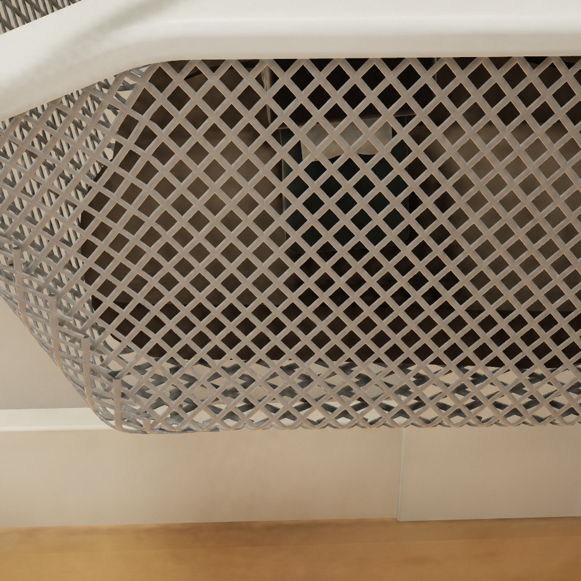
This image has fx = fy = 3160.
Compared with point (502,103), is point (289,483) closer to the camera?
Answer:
Nope.
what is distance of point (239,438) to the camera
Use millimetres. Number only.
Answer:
1529
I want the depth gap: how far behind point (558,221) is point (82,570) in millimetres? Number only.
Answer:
1004
